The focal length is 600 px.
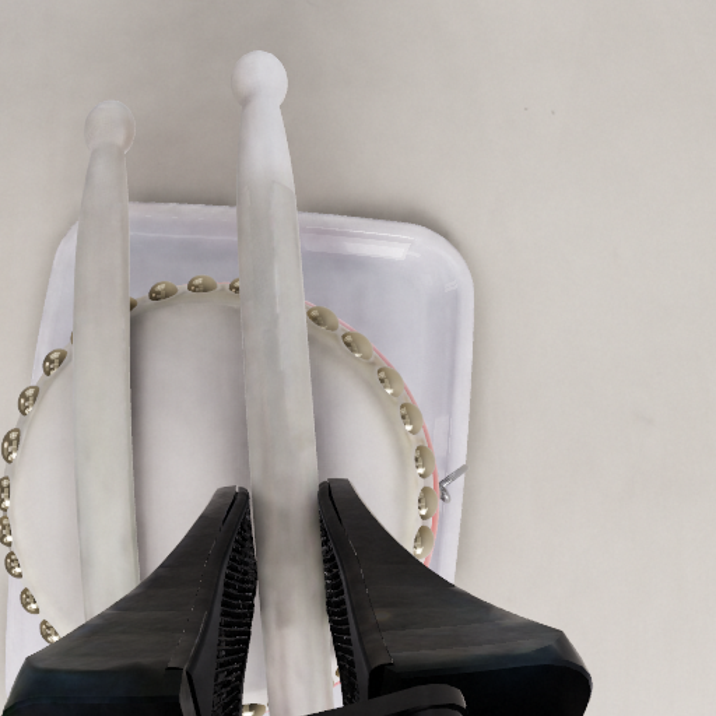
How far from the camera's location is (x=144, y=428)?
14.4 cm

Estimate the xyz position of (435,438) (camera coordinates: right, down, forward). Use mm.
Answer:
(34, 34, 257)

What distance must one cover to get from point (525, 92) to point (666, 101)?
10.0cm

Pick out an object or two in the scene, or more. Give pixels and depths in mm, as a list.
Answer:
- drumstick (265, 195): 129 mm

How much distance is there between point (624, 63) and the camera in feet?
1.06

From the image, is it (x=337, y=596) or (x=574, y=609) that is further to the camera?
(x=574, y=609)

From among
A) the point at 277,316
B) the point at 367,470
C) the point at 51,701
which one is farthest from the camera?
the point at 367,470

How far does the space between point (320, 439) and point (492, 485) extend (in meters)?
0.14

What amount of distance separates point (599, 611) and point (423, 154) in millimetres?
240

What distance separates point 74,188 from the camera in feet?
0.90

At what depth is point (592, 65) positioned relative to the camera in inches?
12.55

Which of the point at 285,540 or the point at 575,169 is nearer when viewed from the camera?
the point at 285,540

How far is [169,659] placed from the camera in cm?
5.7

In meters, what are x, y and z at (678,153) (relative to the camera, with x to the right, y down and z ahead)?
(0.194, -0.123, 0.311)

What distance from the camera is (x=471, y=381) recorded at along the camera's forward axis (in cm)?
27.1

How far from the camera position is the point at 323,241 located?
0.27 meters

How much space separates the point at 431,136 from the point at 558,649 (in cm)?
27.9

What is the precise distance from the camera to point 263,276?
0.409ft
